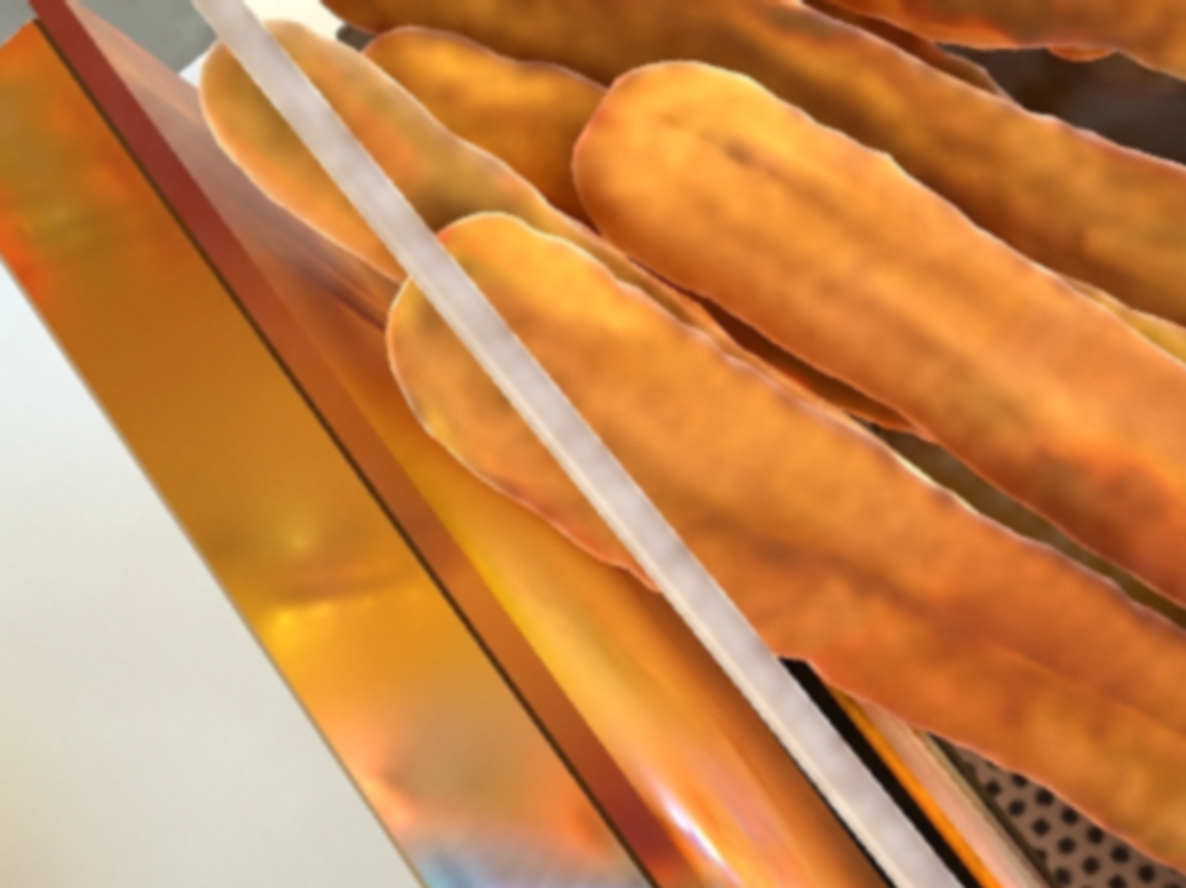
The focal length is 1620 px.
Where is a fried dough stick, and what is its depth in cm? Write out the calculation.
Position in the image: (1179, 515)
Edges: (1010, 496), (1124, 322)
Span in the image = sqrt((1124 - 1010)^2 + (496 - 322)^2) = 208 px
True span ≈ 4.2 cm
Distance from the camera = focal length * true span / span in the image = 1620 * 4.2 / 208 = 32.7 cm
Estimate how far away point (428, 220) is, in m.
0.284
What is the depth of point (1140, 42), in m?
0.355
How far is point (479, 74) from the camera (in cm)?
31.7
